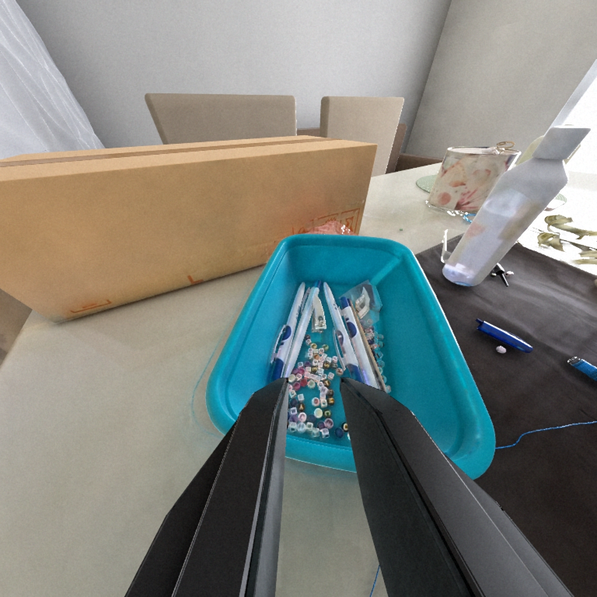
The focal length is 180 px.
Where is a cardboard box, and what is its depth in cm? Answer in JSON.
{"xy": [82, 263], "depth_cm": 20.5}
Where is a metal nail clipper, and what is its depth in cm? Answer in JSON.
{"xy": [317, 321], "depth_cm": 20.0}
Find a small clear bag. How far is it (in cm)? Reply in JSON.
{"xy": [367, 314], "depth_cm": 21.0}
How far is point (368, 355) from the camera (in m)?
0.175
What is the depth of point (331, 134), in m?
0.795
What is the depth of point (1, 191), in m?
0.153
